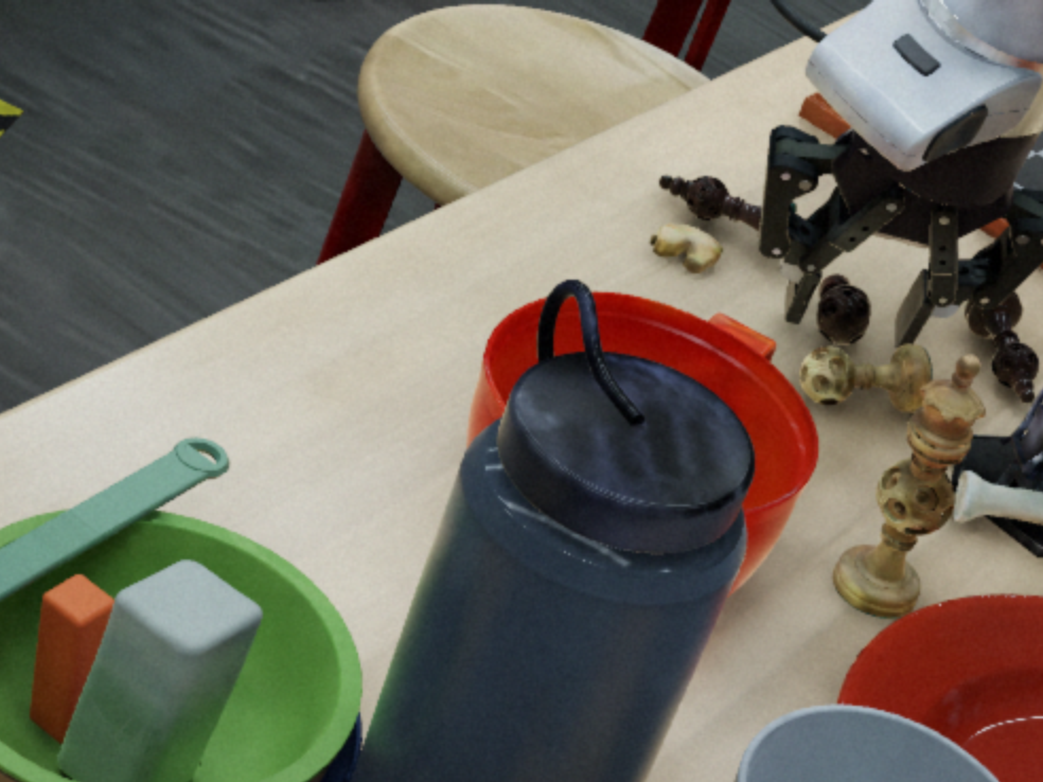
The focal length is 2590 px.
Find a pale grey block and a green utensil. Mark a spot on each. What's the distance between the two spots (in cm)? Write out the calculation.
Pale grey block: at (172, 615), depth ~ 78.7 cm
Green utensil: at (128, 496), depth ~ 89.0 cm
Difference in the image plane ~ 4.6 cm
Depth difference = 89.0 - 78.7 = 10.3 cm
Distance = sqrt(difference in the image plane**2 + depth difference**2) = sqrt(4.6**2 + 10.3**2) = 11.3 cm
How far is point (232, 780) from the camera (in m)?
0.87
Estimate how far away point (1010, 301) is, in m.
1.26
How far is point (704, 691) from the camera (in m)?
1.00
